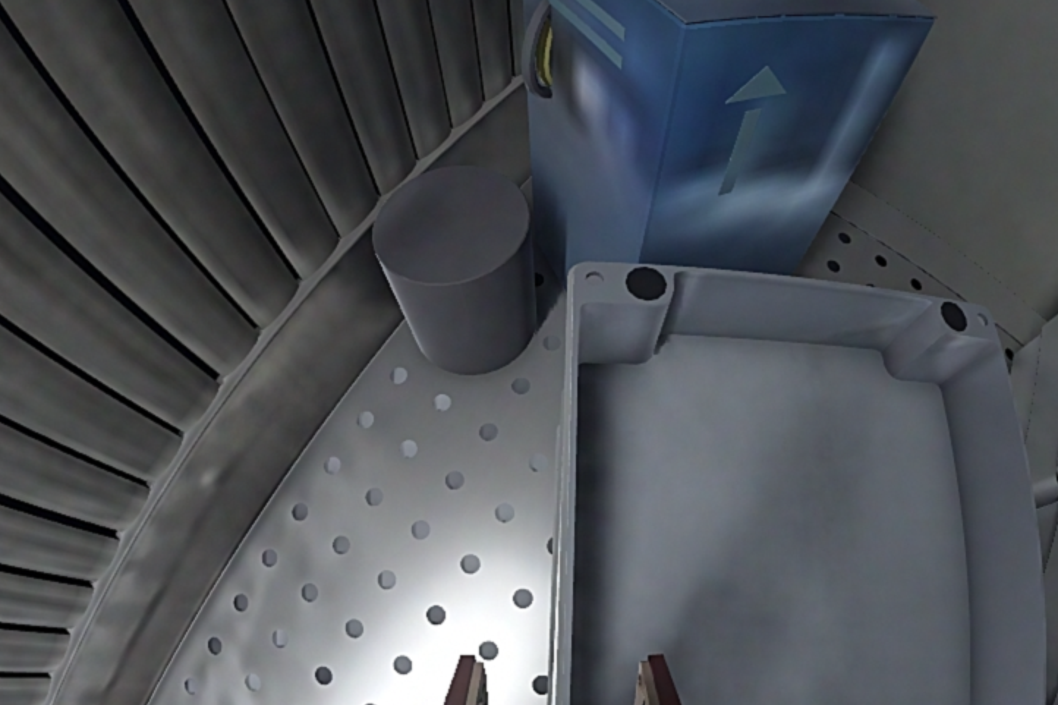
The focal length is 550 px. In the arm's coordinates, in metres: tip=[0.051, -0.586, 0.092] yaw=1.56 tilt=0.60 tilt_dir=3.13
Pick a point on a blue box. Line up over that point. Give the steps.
Blue box: pixel (751, 109)
Where the gripper would land: (561, 694)
Error right in the image ≈ 0.066 m
Error up in the image ≈ 0.177 m
Image right, in the arm's axes = (cos(yaw), sin(yaw)) = (cos(1.56), sin(1.56)) = (0.011, 1.000)
Image up, in the arm's axes = (-sin(yaw), cos(yaw)) = (-1.000, 0.011)
Move = error right × image right + error up × image up = 0.066 × (0.011, 1.000) + 0.177 × (-1.000, 0.011) = (-0.176, 0.068) m
Goal = tip + move = (0.051, -0.586) + (-0.176, 0.068) = (-0.125, -0.518) m
Distance to move = √((-0.176)² + 0.068²) = 0.189 m
Lined up already (within 0.02 m)? 0.189 ≥ 0.02, so no
